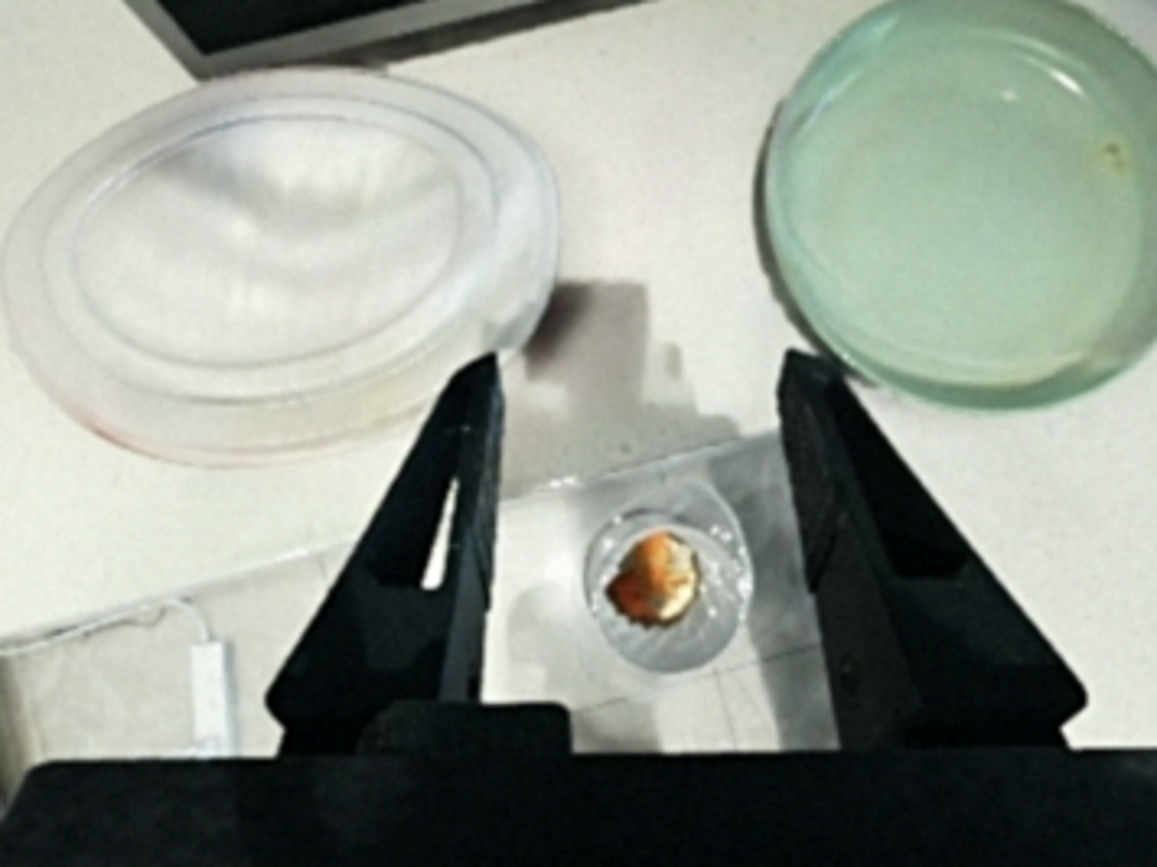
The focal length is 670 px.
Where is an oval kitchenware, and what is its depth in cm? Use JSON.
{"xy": [373, 229], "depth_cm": 28.1}
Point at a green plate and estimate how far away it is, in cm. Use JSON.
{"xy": [1057, 236], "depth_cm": 33.1}
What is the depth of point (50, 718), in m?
1.13
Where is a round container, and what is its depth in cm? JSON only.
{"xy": [663, 653], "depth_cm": 92.6}
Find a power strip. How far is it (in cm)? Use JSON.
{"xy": [210, 728], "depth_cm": 110.7}
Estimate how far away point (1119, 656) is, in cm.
32.2
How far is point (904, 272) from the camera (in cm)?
32.9
